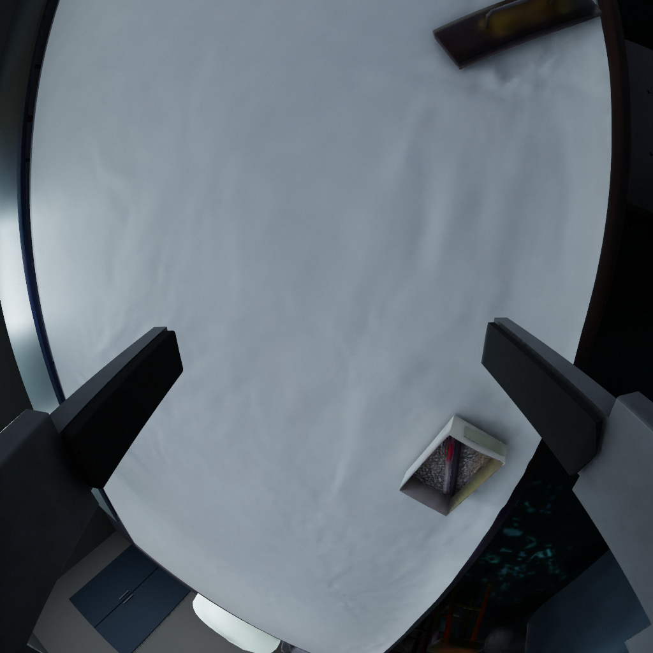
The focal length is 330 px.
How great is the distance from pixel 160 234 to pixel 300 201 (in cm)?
31.2

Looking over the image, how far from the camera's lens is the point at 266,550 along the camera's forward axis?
2.576ft

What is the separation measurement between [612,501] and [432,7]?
1.633 ft

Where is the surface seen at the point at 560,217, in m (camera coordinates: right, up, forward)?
(0.270, 0.125, 0.298)

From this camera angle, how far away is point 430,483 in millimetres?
473

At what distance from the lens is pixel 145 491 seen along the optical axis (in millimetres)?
1042

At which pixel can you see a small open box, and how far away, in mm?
[420, 495], 456 mm

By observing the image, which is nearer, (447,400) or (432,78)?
(432,78)

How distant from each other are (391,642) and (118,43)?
6.329 feet

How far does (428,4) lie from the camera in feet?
0.85

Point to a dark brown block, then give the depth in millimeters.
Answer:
[463,37], 251 millimeters

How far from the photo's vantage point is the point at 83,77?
54.3cm

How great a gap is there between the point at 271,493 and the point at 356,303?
488mm

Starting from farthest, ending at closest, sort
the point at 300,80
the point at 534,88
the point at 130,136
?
the point at 130,136 → the point at 300,80 → the point at 534,88

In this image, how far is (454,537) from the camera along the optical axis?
1.623 feet

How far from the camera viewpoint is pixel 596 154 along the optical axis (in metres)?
0.25

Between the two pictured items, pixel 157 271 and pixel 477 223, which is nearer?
pixel 477 223

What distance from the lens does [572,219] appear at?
29.0 cm

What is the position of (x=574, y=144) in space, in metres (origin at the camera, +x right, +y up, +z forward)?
(0.285, 0.209, 0.260)
